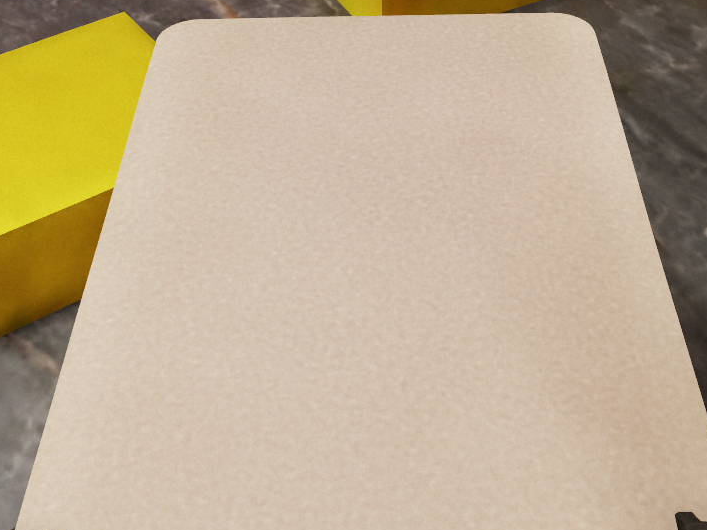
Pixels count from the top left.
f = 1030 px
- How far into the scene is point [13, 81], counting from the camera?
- I'd say 27.9 centimeters.
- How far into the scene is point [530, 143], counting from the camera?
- I'd say 14.0 centimeters.
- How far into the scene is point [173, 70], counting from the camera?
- I'd say 15.7 centimeters.
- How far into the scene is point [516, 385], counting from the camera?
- I'd say 11.0 centimeters.
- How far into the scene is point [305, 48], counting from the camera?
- I'd say 16.0 centimeters.
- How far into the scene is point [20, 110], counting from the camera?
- I'd say 27.0 centimeters.
